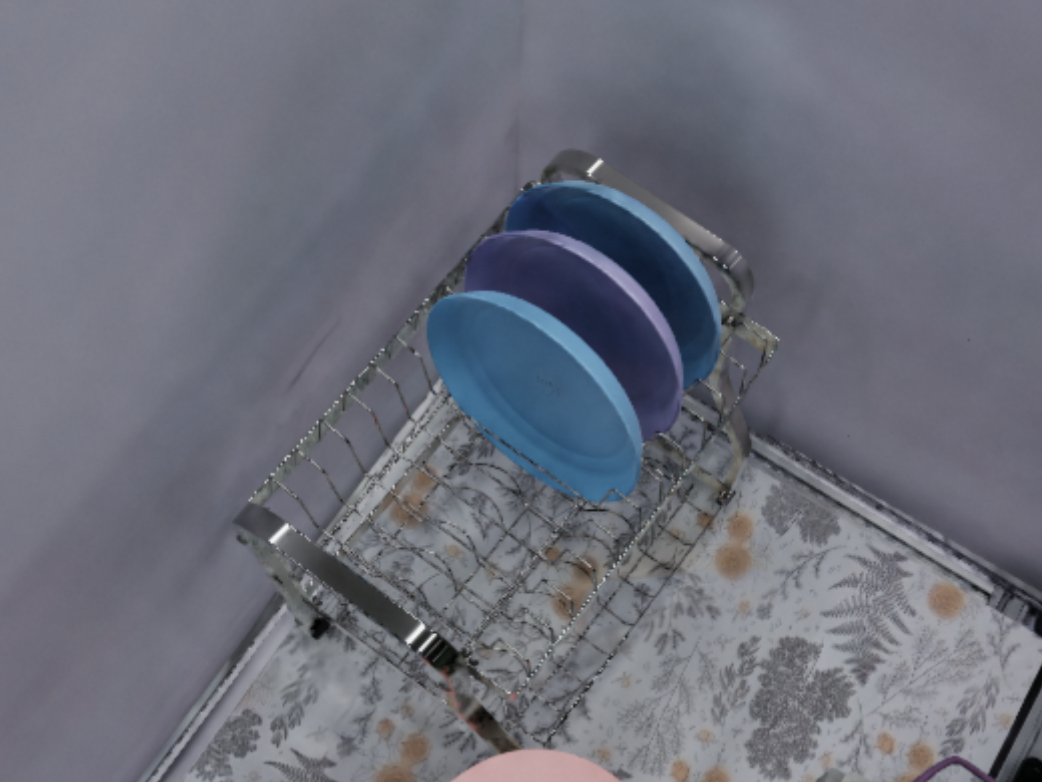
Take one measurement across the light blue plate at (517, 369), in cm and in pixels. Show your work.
Actual span: about 19.8 cm
Edge pixels: (442, 296), (635, 489)
Span in the image = sqrt((635 - 442)^2 + (489 - 296)^2) = 273 px
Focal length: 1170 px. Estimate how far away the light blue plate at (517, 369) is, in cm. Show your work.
Distance = focal length * actual span / span in the image = 1170 * 19.8 / 273 = 84.9 cm
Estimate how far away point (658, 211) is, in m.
0.92
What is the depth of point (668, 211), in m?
0.92
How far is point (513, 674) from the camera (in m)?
1.22
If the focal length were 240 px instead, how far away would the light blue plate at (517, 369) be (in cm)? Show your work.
Distance = focal length * actual span / span in the image = 240 * 19.8 / 273 = 17.4 cm
